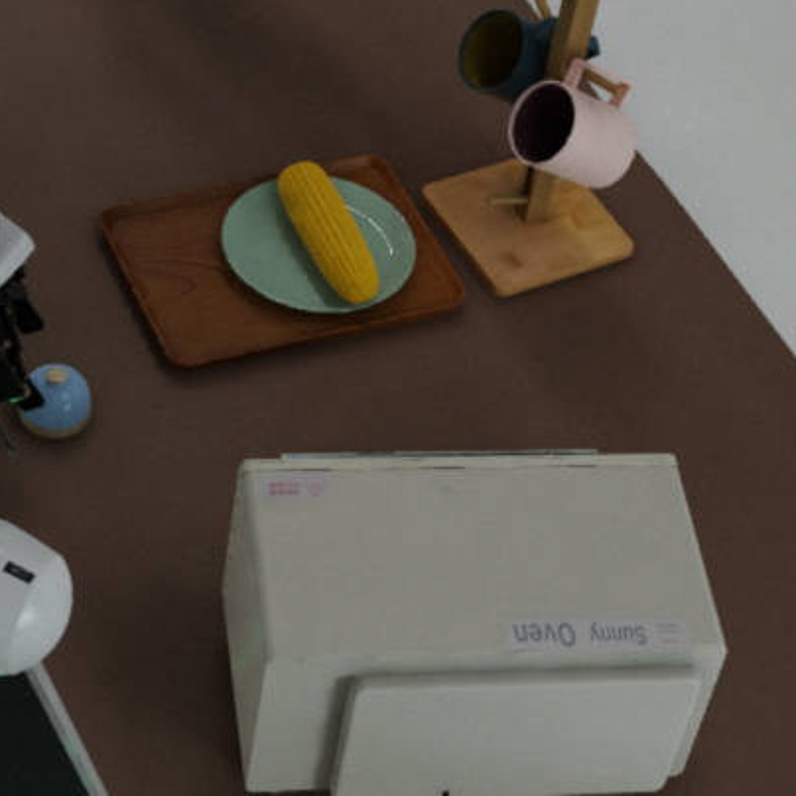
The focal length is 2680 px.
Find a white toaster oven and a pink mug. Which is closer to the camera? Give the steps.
White toaster oven: at (605, 615), depth ≈ 205.4 cm
Pink mug: at (596, 134), depth ≈ 245.6 cm
Compare the depths: 205.4 < 245.6
Closer: white toaster oven
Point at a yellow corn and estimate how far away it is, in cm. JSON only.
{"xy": [331, 219], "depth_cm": 252.3}
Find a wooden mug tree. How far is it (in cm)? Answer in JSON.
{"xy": [505, 201], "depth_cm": 259.8}
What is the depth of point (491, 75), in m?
2.58
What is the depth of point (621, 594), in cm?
207.0
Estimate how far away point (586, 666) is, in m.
2.04
